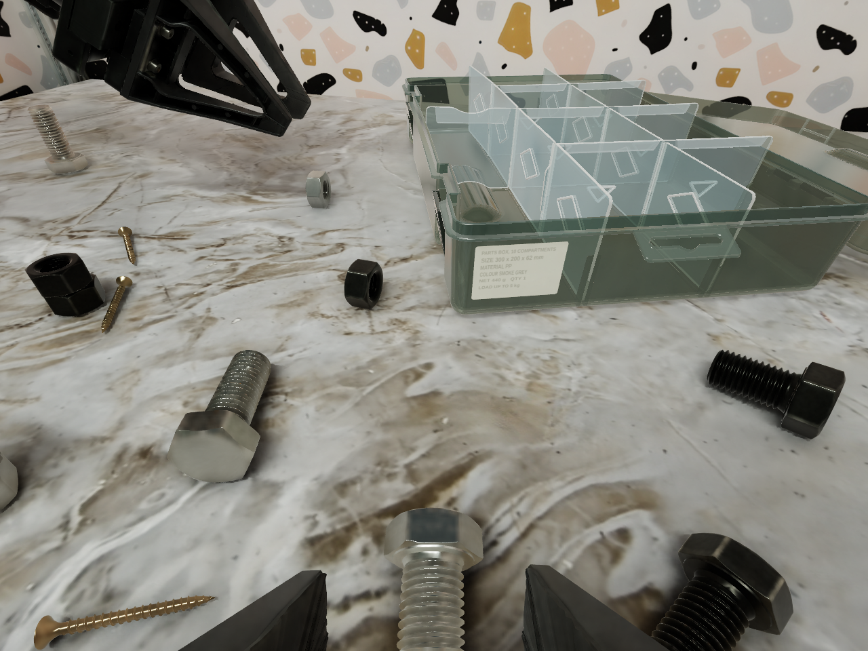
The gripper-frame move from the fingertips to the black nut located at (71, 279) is 16.5 cm to the left, 5.3 cm up and 13.7 cm forward.
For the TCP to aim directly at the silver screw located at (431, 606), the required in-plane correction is 0.2 cm to the right and 2.0 cm down.
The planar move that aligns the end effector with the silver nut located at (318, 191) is 7.5 cm to the left and 10.9 cm up.
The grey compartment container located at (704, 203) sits 22.4 cm from the gripper's fingertips.
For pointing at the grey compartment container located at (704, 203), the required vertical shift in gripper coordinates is up.
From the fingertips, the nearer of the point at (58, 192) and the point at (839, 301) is the point at (839, 301).
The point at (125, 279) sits 23.1 cm from the gripper's fingertips.
